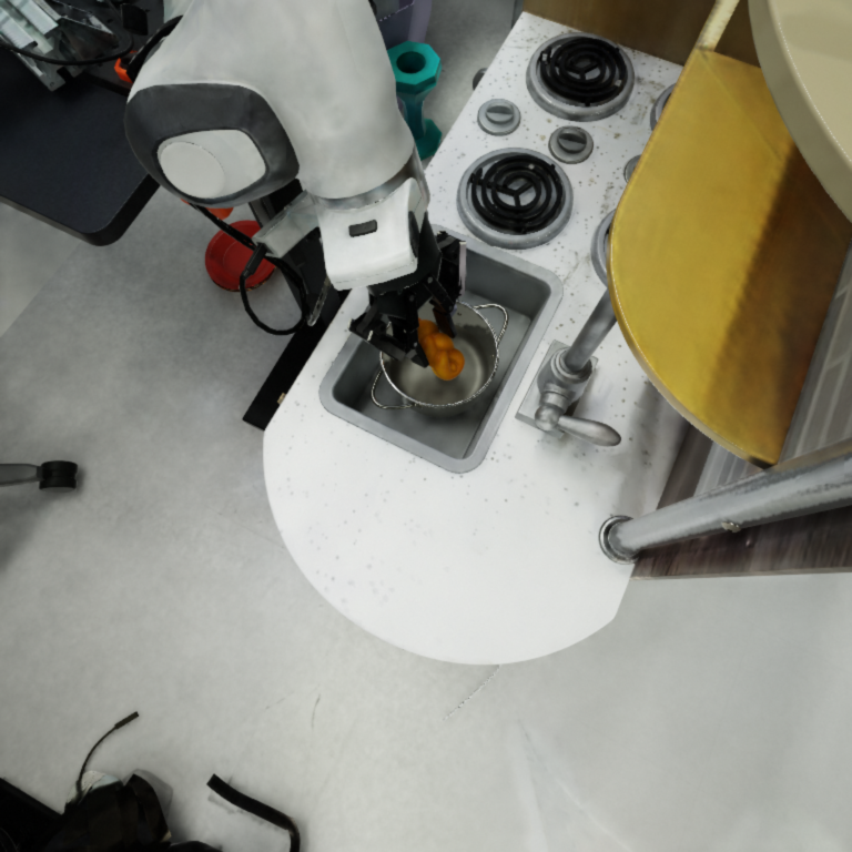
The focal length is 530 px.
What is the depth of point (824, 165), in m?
0.126
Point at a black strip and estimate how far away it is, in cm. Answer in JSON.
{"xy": [295, 839], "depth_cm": 89.1}
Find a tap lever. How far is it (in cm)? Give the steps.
Location: (598, 434)
Edges: (538, 408), (615, 430)
Size in the image = √((615 - 538)² + (430 - 408)²) = 80 px
Real size ≈ 7.1 cm
Distance = focal length × real size / size in the image = 530 × 7.1 / 80 = 47.0 cm
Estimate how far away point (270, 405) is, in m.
1.122
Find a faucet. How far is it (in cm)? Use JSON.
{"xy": [584, 341], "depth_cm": 42.9}
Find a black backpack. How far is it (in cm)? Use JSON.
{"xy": [90, 799], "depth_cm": 85.6}
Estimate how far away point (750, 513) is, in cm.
28.5
